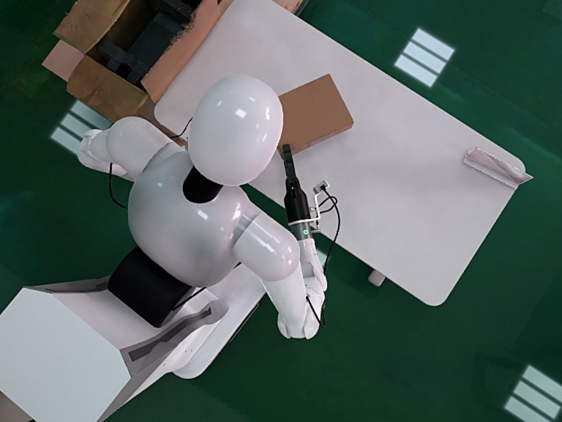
Between the point at column 115, row 290 and the card stand at column 513, row 179, the one lying at greater depth is the card stand at column 513, row 179.
The range from the camera to the point at column 453, row 78 is 2.6 m.
The point at column 555, row 407 sits 2.4 m from the camera.
The distance between the camera and the point at column 242, row 139 comes out to 1.0 m.
The image puts the point at column 252, row 363 at a depth of 2.5 m.
The straight-line distance between the card stand at column 513, row 179 and the point at column 453, row 78 is 1.0 m.
In camera coordinates, the point at column 181, row 202 has a depth of 1.2 m.
